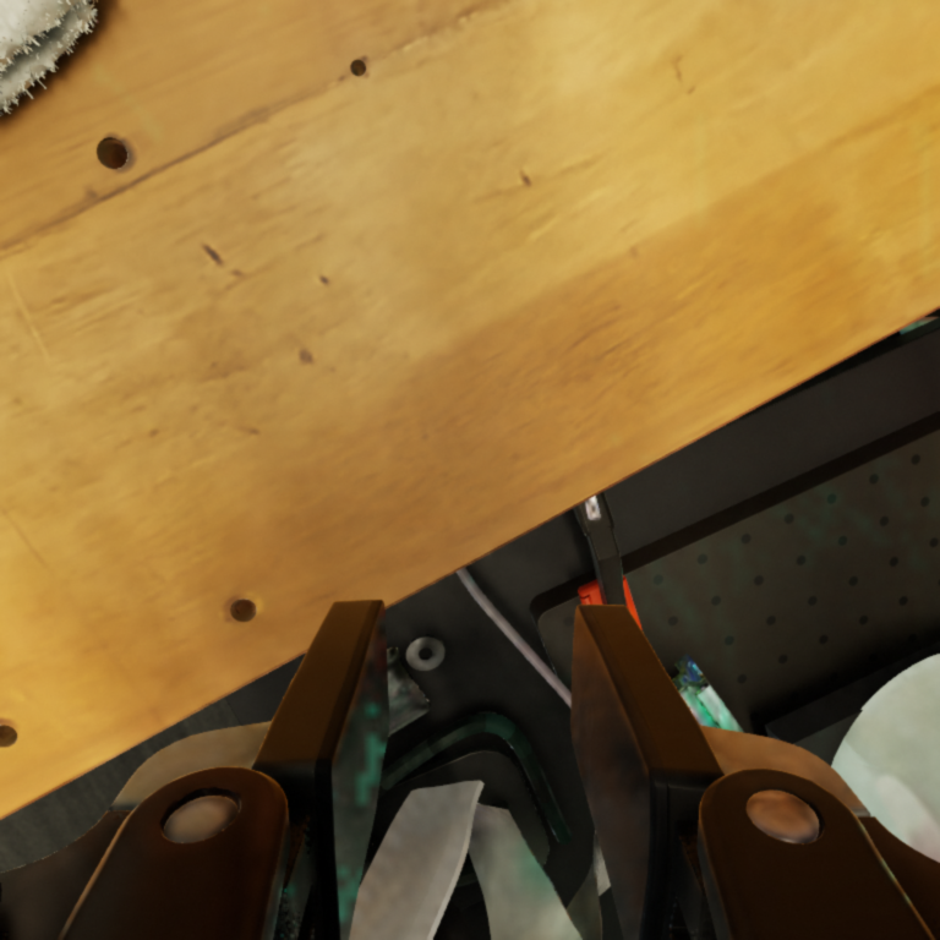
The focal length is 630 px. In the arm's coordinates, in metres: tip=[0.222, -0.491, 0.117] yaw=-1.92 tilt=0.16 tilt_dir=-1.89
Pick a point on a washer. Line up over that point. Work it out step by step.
Washer: pixel (410, 651)
Spot straight below the gripper: (418, 488)
Gap right in the picture ~ 0.002 m
Gap up in the picture ~ -0.108 m
Picture right, in the arm's axes = (cos(yaw), sin(yaw)) = (cos(-1.92), sin(-1.92)) = (-0.342, -0.940)
Picture up, in the arm's axes = (-sin(yaw), cos(yaw)) = (0.940, -0.342)
Move = gap right * picture right + gap up * picture up = 0.002 * (-0.342, -0.940) + (-0.108) * (0.940, -0.342) = (-0.102, 0.035) m
Target = tip + move = (0.222, -0.491) + (-0.102, 0.035) = (0.120, -0.456) m
Distance to move = sqrt((-0.102)**2 + 0.035**2) = 0.108 m
Lined up before moving (within 0.02 m)? 0.108 >= 0.02, so no
